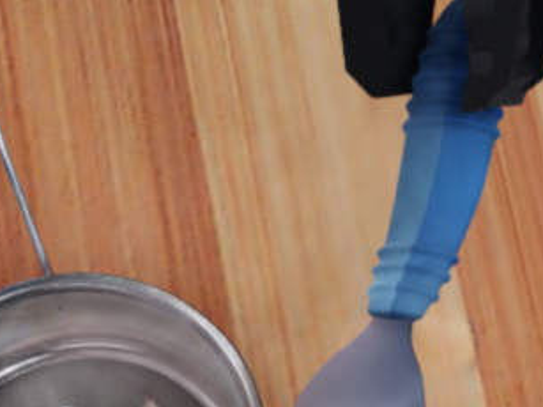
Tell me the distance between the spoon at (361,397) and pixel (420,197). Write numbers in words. Fifty-eight millimetres.
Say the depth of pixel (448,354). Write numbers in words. Eight hundred fifteen millimetres.
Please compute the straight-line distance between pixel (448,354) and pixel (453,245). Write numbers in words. Seventy-seven millimetres.
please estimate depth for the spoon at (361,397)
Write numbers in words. Seven hundred nineteen millimetres.
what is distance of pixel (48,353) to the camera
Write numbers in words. Eight hundred twenty-three millimetres.
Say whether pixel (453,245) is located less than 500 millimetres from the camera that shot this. No.
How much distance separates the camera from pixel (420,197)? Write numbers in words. Seven hundred fifty-two millimetres.
